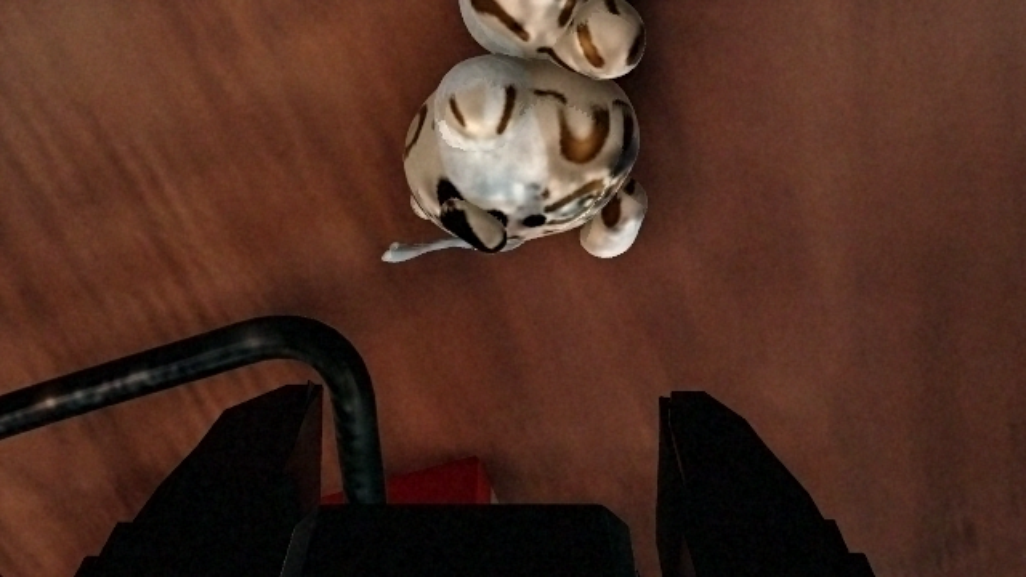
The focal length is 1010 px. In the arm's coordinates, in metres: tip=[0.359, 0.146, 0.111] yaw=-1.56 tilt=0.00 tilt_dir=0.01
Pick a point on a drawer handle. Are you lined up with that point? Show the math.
Drawer handle: pixel (238, 350)
Going straight down, the gripper lands at: (493, 255)
Gap right in the picture ≈ -0.046 m
Gap up in the picture ≈ -0.002 m
Picture right, in the arm's axes = (cos(yaw), sin(yaw)) = (cos(-1.56), sin(-1.56)) = (0.011, -1.000)
Picture up, in the arm's axes = (-sin(yaw), cos(yaw)) = (1.000, 0.011)
Move = gap right · picture right + gap up · picture up = -0.046 · (0.011, -1.000) + (-0.002) · (1.000, 0.011) = (-0.003, 0.046) m
Goal = tip + move = (0.359, 0.146) + (-0.003, 0.046) = (0.356, 0.192) m
Distance to move = √((-0.003)² + 0.046²) = 0.046 m
Lined up (within 0.02 m)? 0.046 ≥ 0.02, so no
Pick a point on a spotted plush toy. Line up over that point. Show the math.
Spotted plush toy: pixel (525, 111)
Going straight down, the gripper lands at: (493, 255)
Gap right in the picture ≈ 0.006 m
Gap up in the picture ≈ 0.041 m
Picture right, in the arm's axes = (cos(yaw), sin(yaw)) = (cos(-1.56), sin(-1.56)) = (0.011, -1.000)
Picture up, in the arm's axes = (-sin(yaw), cos(yaw)) = (1.000, 0.011)
Move = gap right · picture right + gap up · picture up = 0.006 · (0.011, -1.000) + 0.041 · (1.000, 0.011) = (0.041, -0.006) m
Goal = tip + move = (0.359, 0.146) + (0.041, -0.006) = (0.400, 0.140) m
Distance to move = √(0.041² + (-0.006)²) = 0.041 m
Lined up already (within 0.02 m)? 0.041 ≥ 0.02, so no
